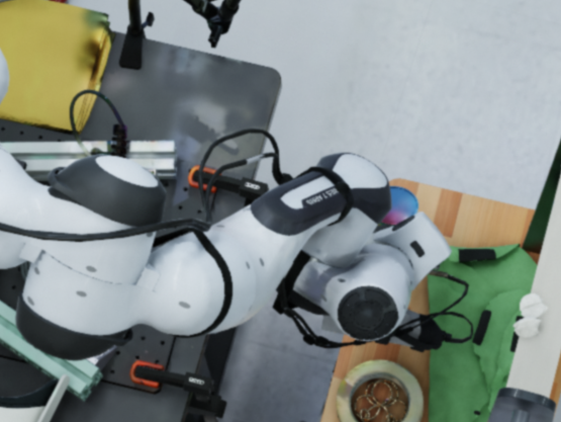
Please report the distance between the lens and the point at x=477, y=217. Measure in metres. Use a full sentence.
In this image, the depth of the point at x=477, y=217 is roughly 2.90 m.
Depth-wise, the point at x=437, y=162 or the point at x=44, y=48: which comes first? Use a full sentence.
For the point at x=437, y=162 versus the point at x=44, y=48, closer to the camera is the point at x=44, y=48.
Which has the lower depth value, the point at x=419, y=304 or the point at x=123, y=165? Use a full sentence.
The nearer to the camera, of the point at x=419, y=304 and the point at x=123, y=165, is the point at x=123, y=165.
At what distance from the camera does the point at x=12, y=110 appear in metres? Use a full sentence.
The camera is separated from the point at x=12, y=110 by 2.81 m.
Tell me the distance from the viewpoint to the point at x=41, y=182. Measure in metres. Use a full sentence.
The point at x=41, y=182 appears at a camera distance of 2.78 m.
